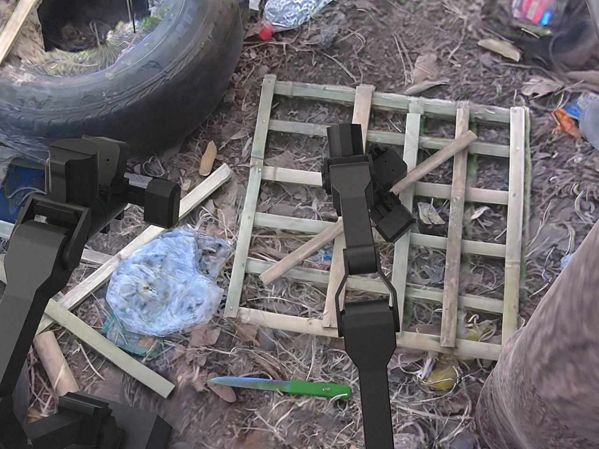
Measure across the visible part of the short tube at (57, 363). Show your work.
Actual span ≈ 3.8 cm
Endpoints: (44, 369), (65, 360)
Apparent span = √((65 − 44)² + (369 − 360)²) = 23 px
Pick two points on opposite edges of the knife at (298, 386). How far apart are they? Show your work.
Actual span ≈ 23.9 cm
Endpoints: (211, 378), (350, 392)
Apparent span = √((350 − 211)² + (392 − 378)²) = 140 px
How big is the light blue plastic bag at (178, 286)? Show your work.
Actual span ≈ 21.2 cm
Endpoints: (110, 281), (224, 290)
Apparent span = √((224 − 110)² + (290 − 281)²) = 114 px
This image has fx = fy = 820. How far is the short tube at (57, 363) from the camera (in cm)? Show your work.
Depth = focal length × actual span ÷ apparent span = 820 × 3.8 ÷ 23 = 135.5 cm
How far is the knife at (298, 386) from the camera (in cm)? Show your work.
Depth = focal length × actual span ÷ apparent span = 820 × 23.9 ÷ 140 = 140.0 cm
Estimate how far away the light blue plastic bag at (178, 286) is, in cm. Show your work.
Depth = focal length × actual span ÷ apparent span = 820 × 21.2 ÷ 114 = 152.5 cm
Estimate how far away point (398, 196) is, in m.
1.555
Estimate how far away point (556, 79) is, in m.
1.630
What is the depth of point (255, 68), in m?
1.680
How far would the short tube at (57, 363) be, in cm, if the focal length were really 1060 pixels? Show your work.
Depth = focal length × actual span ÷ apparent span = 1060 × 3.8 ÷ 23 = 175.1 cm
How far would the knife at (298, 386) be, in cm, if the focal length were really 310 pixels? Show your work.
Depth = focal length × actual span ÷ apparent span = 310 × 23.9 ÷ 140 = 52.9 cm
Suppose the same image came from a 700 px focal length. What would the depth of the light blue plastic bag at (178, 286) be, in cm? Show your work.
Depth = focal length × actual span ÷ apparent span = 700 × 21.2 ÷ 114 = 130.2 cm
